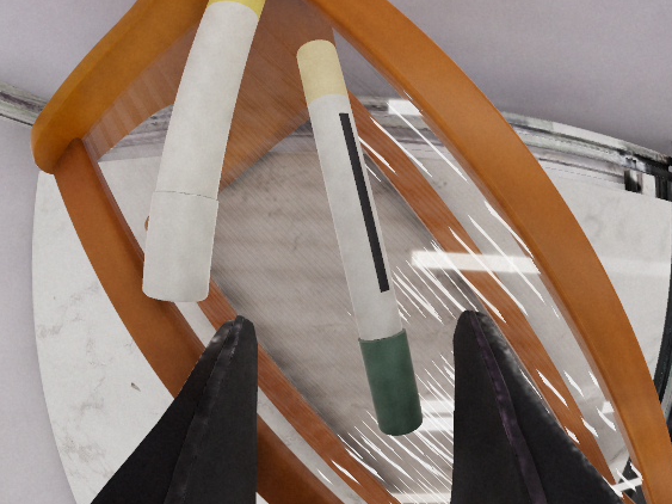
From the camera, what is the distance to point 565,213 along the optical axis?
0.293 ft

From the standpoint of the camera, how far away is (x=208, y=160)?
0.090 m

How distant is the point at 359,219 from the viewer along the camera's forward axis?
0.087 metres

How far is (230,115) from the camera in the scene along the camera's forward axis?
9.6 centimetres

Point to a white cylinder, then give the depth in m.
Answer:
[193,134], 0.086 m

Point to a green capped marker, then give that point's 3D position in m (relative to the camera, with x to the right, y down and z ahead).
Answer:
(381,295), at (0.012, 0.011, 0.087)

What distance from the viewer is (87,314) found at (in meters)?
0.288

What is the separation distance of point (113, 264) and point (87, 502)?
489 millimetres

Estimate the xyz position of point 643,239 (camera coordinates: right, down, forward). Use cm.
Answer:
(28.5, -1.5, 22.4)

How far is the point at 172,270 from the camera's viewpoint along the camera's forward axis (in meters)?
0.086

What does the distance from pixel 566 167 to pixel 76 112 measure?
0.363 m

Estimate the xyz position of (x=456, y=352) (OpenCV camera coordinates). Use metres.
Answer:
(0.031, 0.026, 0.082)

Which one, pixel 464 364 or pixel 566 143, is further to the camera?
pixel 566 143

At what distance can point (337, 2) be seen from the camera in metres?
0.097

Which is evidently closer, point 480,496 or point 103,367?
point 480,496

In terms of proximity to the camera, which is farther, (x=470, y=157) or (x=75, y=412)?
(x=75, y=412)

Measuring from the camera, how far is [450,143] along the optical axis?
3.82 inches

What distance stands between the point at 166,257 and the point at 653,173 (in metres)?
0.429

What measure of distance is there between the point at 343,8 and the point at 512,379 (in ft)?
0.396
